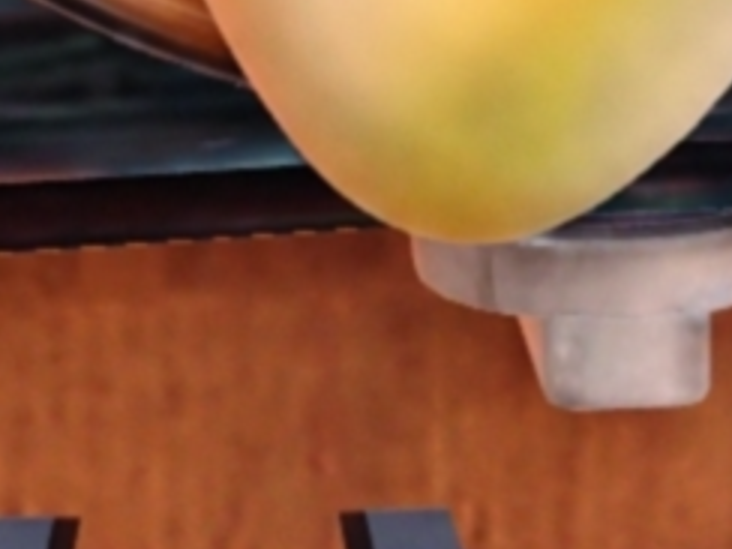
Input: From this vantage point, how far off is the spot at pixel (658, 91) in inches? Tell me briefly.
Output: Approximately 4.0in.
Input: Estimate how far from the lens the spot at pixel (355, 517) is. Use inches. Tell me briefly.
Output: It's roughly 6.0in from the lens.
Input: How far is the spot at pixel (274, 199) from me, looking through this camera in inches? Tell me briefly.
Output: About 6.3in from the camera.
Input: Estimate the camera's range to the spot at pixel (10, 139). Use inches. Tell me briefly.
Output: Around 5.8in.
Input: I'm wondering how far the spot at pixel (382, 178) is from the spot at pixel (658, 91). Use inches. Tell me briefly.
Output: Around 0.4in.
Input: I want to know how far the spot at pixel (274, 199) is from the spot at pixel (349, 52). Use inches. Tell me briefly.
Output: Somewhere around 2.4in.
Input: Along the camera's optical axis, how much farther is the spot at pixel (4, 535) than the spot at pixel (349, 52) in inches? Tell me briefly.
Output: My estimate is 2.0in.
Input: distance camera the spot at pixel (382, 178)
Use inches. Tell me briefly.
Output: Approximately 4.0in.
